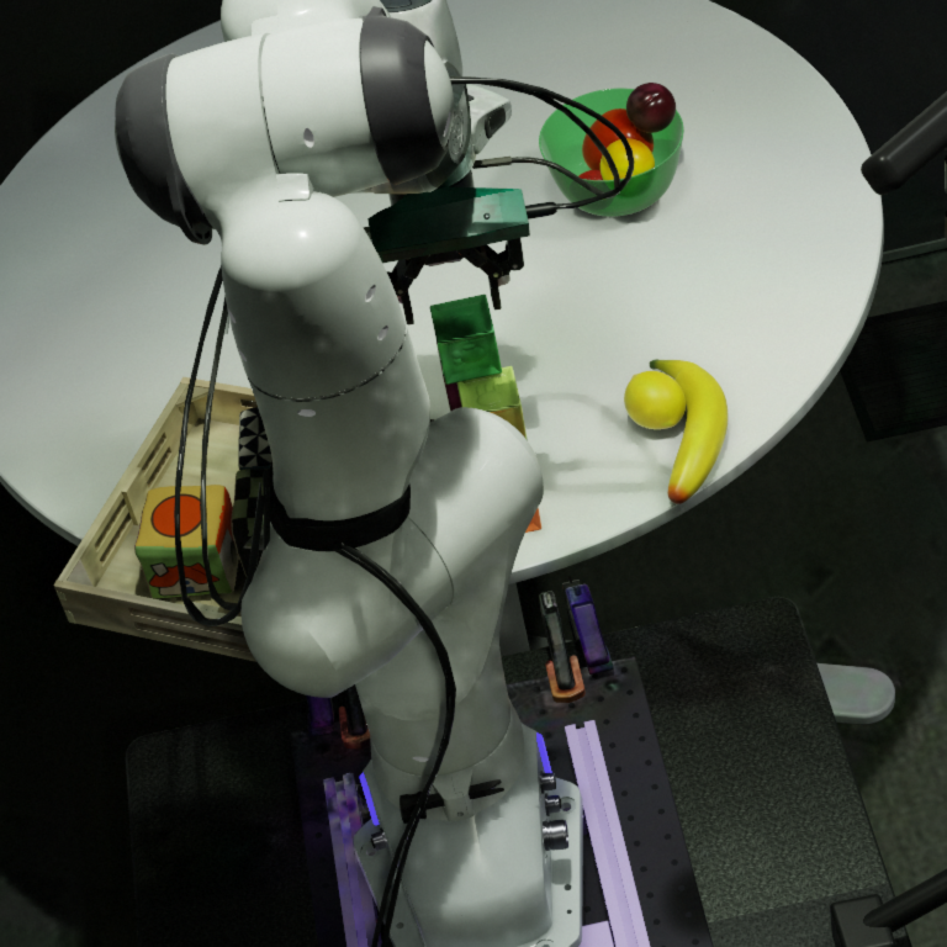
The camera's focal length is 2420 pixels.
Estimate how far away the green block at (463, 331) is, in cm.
224.1
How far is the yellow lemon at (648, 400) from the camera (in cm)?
226.4
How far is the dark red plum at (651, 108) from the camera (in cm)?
246.8
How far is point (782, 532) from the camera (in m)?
3.198
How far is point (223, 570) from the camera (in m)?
2.222
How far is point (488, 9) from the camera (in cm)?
283.9
